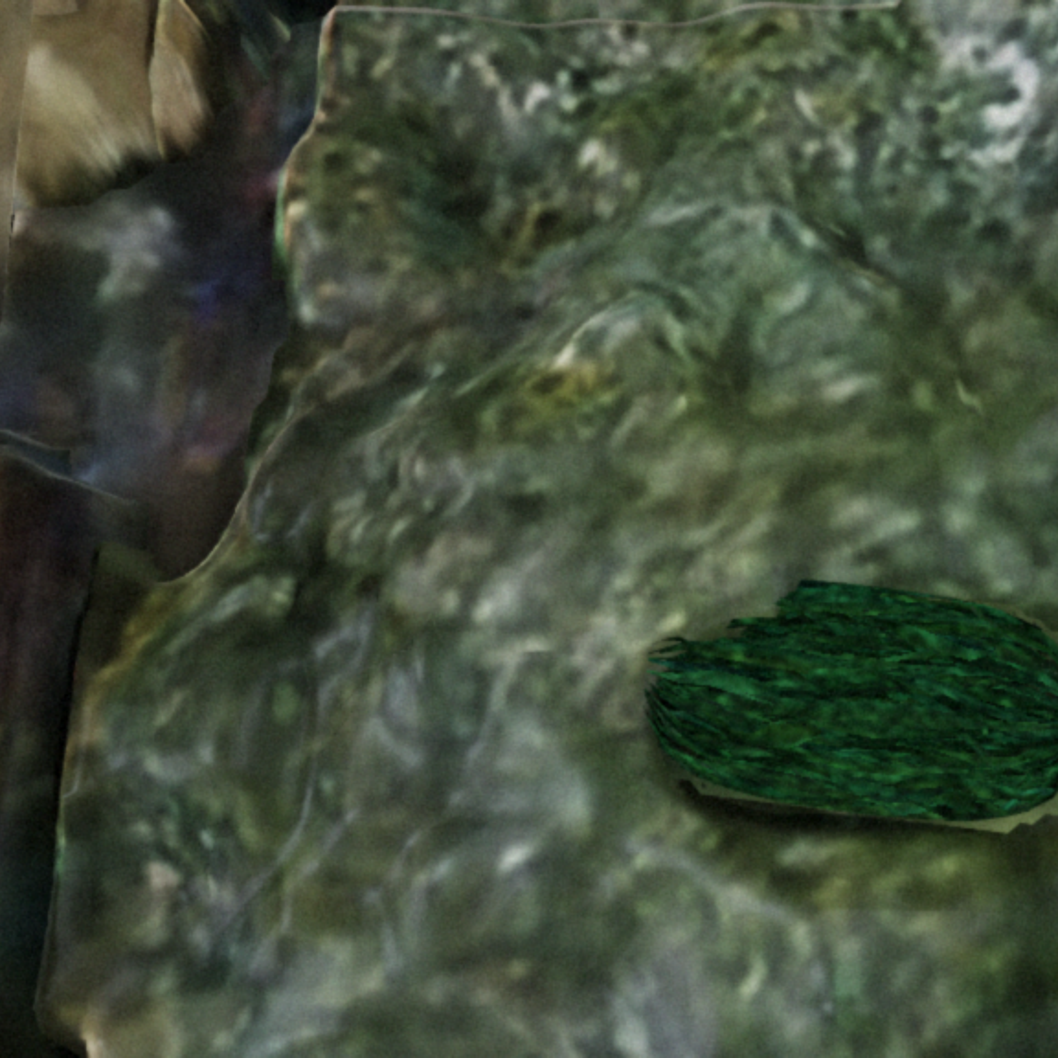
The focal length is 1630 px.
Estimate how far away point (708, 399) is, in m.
0.44
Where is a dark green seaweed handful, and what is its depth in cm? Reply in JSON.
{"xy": [978, 706], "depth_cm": 40.4}
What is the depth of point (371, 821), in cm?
39.8
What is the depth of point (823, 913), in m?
0.38
